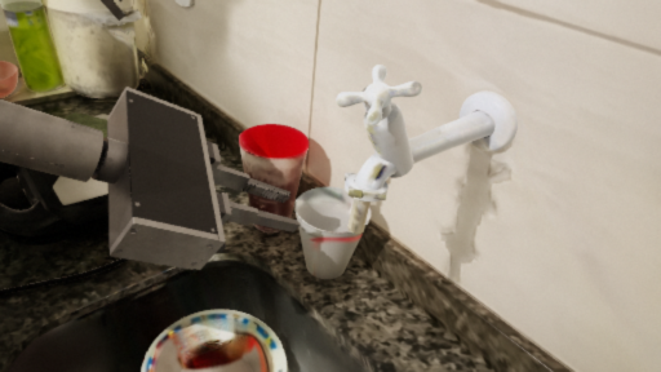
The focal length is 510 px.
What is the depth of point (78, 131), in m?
0.387
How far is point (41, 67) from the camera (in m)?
0.932
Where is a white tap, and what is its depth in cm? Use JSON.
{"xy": [491, 111], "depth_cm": 45.4}
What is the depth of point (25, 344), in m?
0.521
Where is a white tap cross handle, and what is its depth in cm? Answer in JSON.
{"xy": [380, 89], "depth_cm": 33.6}
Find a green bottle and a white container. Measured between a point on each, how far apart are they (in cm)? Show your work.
Green bottle: at (36, 52), depth ~ 91.6 cm
White container: at (129, 17), depth ~ 91.2 cm
Gap in the image plane ~ 18.1 cm
Depth gap = 91.6 - 91.2 = 0.4 cm
Straight-line distance = sqrt(gap in the image plane**2 + depth gap**2) = sqrt(18.1**2 + 0.4**2) = 18.1 cm
